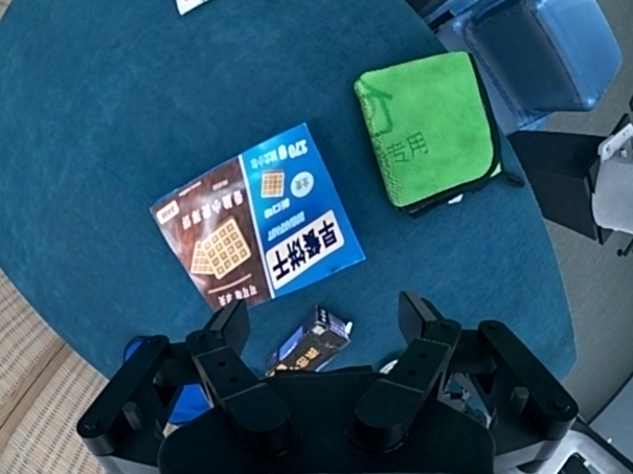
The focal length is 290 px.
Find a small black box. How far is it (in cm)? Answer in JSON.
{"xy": [314, 337], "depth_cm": 31.1}
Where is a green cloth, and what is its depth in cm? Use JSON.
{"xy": [437, 133], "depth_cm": 25.4}
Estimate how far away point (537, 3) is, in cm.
20.0
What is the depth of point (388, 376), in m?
0.069
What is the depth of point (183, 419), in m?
0.376
